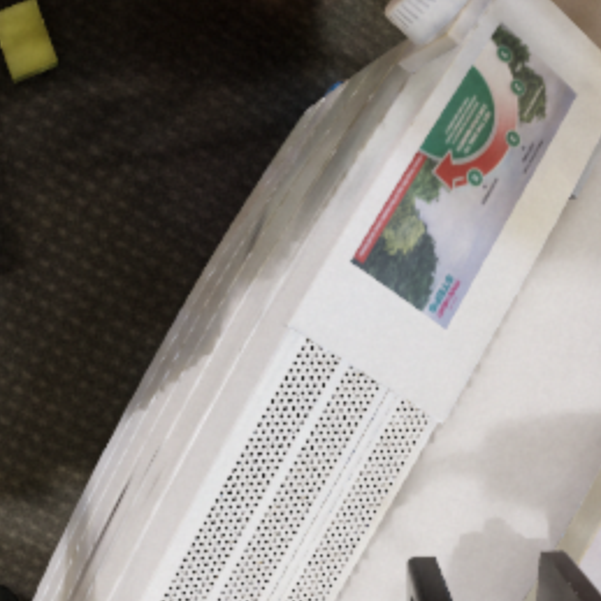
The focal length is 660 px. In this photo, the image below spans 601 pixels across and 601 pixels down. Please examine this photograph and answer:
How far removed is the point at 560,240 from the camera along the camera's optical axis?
0.427 meters

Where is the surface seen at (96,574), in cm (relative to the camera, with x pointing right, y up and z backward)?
(-17.0, -21.4, -48.6)

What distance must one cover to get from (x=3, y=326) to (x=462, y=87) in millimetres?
729

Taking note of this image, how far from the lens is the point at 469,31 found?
0.415 m

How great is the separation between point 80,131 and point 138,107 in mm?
89

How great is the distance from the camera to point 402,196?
0.395m

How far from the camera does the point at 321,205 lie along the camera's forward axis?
469mm

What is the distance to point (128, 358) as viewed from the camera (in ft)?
3.100

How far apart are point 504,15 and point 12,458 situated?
84.4 centimetres

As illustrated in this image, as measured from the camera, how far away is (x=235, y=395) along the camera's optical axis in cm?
39.7

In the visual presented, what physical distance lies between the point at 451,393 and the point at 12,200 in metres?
0.727

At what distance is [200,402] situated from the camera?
1.516 feet

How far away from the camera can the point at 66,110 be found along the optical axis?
907 mm

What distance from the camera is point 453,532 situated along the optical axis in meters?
0.347

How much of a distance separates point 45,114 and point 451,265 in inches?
28.34

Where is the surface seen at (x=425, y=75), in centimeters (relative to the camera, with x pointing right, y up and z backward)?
(8.3, 15.9, -44.0)

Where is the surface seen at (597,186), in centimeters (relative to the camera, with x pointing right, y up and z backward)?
(20.0, 8.7, -42.5)
